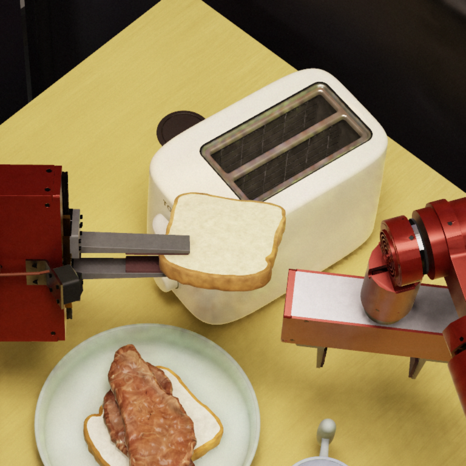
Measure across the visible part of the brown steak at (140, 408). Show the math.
True span: about 5.5 cm
Edge pixels: (120, 414), (178, 399)
Span in the image = sqrt((178 - 120)^2 + (414 - 399)^2) = 60 px
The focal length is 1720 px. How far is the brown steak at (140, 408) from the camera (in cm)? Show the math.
Distance from the camera = focal length * true span / span in the image = 1720 * 5.5 / 60 = 157.7 cm
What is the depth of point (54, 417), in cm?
161.8
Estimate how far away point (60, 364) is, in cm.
162.3
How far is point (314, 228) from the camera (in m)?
1.636
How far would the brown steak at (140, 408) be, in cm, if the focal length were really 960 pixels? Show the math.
Distance from the camera = focal length * true span / span in the image = 960 * 5.5 / 60 = 88.0 cm
